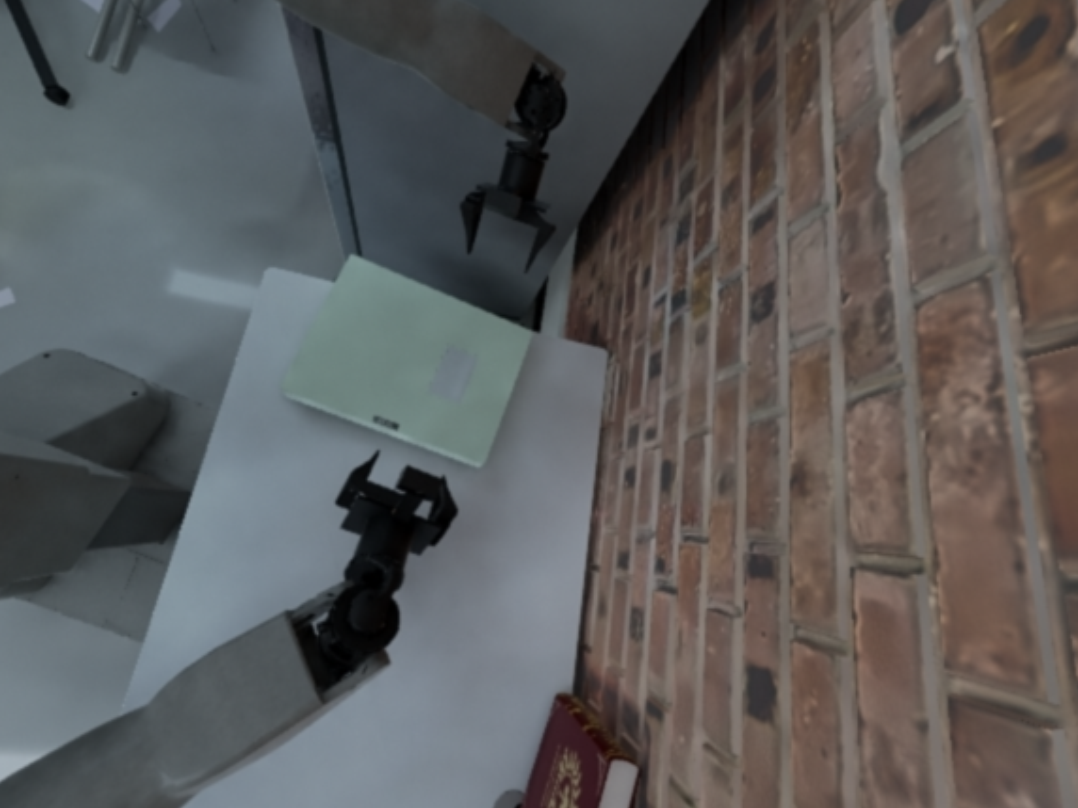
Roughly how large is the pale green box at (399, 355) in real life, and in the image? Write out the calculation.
Physical span ≈ 31.7 cm
Edges: (312, 323), (510, 397)
Span in pixels = √((510 − 312)² + (397 − 323)²) = 211 px
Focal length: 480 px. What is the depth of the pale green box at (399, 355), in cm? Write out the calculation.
Distance from the camera = focal length × physical span ÷ span in pixels = 480 × 31.7 ÷ 211 = 72.1 cm
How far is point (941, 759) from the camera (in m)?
0.274
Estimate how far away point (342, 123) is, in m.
0.871
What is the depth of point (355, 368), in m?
0.714
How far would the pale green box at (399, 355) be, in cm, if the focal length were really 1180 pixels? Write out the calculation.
Distance from the camera = focal length × physical span ÷ span in pixels = 1180 × 31.7 ÷ 211 = 177.3 cm
